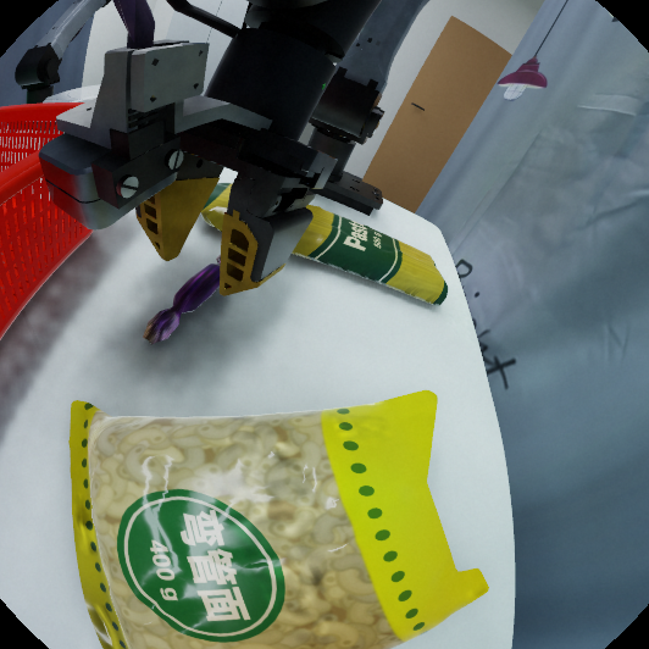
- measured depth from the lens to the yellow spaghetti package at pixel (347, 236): 0.265 m.
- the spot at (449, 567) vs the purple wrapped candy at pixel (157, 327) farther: The purple wrapped candy at pixel (157, 327).
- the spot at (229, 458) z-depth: 0.092 m.
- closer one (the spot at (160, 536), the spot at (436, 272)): The spot at (160, 536).
